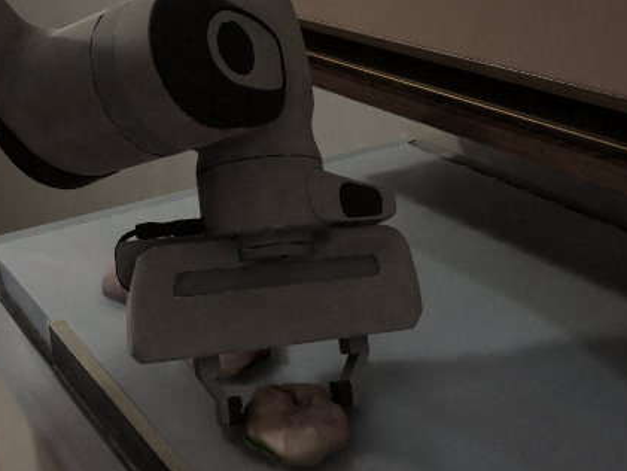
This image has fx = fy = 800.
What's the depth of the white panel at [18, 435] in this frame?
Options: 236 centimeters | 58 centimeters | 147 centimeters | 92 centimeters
58 centimeters
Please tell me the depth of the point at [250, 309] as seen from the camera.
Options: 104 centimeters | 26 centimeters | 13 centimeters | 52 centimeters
52 centimeters
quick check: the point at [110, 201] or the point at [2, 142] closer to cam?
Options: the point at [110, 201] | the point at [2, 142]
the point at [2, 142]
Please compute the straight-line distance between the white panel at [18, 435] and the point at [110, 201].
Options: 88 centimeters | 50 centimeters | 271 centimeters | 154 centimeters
154 centimeters
